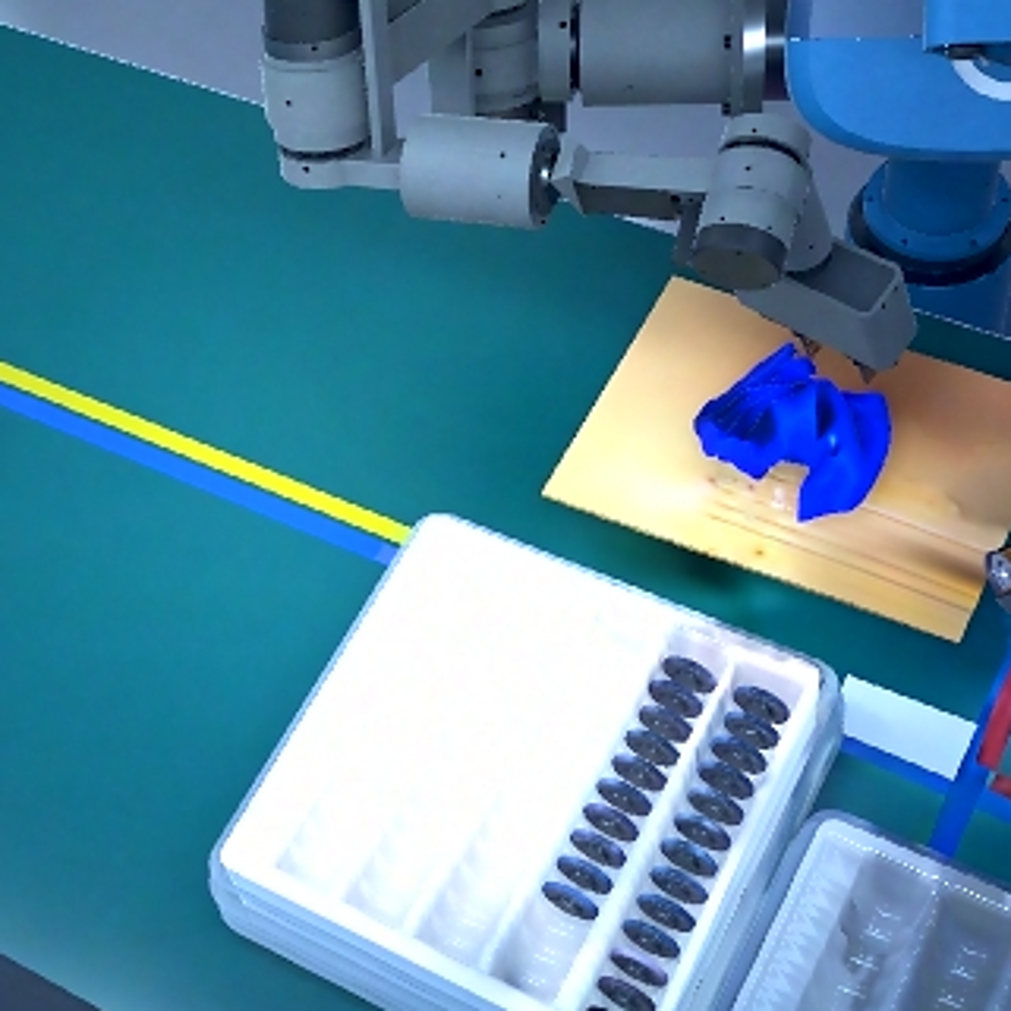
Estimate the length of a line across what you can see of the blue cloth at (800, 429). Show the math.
Real size ≈ 14.4 cm
Opposite edges: (737, 383), (875, 483)
Size in pixels = √((875 - 737)² + (483 - 383)²) = 170 px
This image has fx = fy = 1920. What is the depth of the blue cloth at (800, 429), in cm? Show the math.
Depth = focal length × real size / size in pixels = 1920 × 14.4 / 170 = 162.6 cm
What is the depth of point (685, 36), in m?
1.455
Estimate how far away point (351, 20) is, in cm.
128.9
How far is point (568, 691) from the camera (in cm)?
141.3
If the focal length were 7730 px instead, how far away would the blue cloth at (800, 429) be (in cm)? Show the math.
Depth = focal length × real size / size in pixels = 7730 × 14.4 / 170 = 654.8 cm
